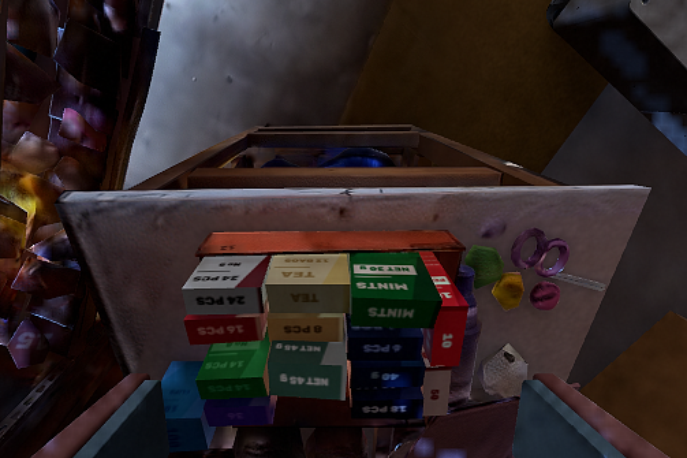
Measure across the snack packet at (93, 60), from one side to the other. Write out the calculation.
True size ≈ 8.3 cm
Edge pixels: (82, 83), (105, 37)
Size in the image = √((105 - 82)² + (83 - 37)²) = 51 px
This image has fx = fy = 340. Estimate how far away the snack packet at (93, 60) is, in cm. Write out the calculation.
Distance from the camera = focal length × true size / size in the image = 340 × 8.3 / 51 = 55.3 cm
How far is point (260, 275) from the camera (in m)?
0.241
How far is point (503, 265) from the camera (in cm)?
30.5
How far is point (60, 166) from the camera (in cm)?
63.1
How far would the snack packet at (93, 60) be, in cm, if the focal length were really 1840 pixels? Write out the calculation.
Distance from the camera = focal length × true size / size in the image = 1840 × 8.3 / 51 = 299.5 cm
